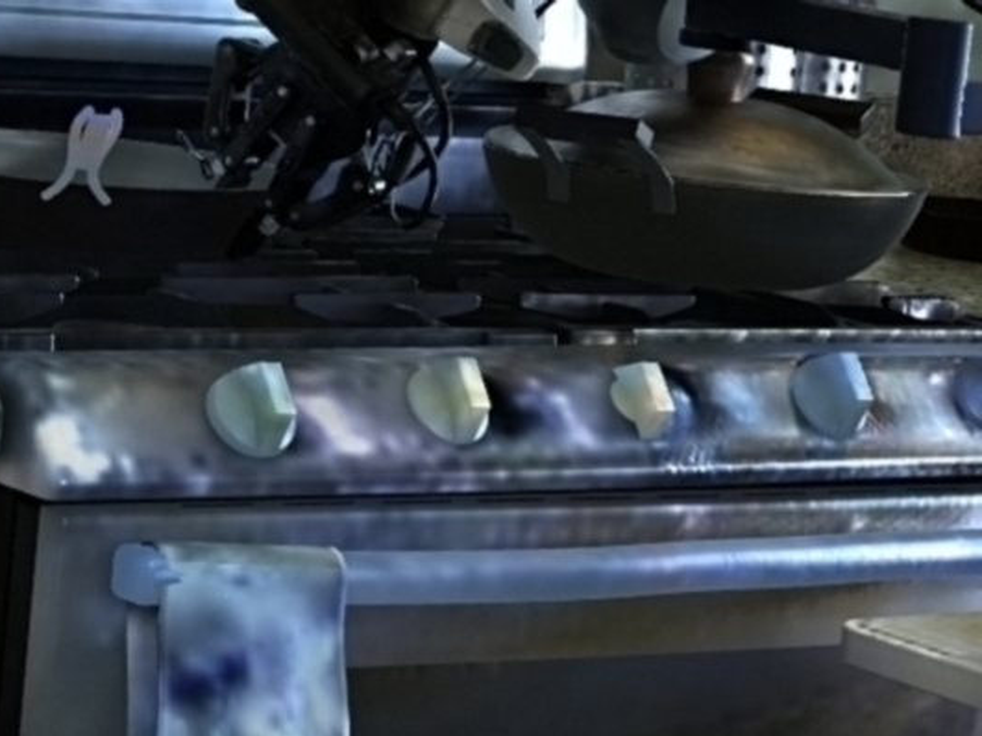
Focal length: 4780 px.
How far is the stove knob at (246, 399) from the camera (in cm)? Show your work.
Real span ≈ 4.9 cm
Endpoints: (236, 368), (266, 456)
Span in pixels = √((266 − 236)² + (456 − 368)²) = 93 px
Distance = focal length × real span / span in pixels = 4780 × 4.9 / 93 = 251.8 cm
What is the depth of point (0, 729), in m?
2.43
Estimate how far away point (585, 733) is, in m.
2.59
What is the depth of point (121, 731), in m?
2.42
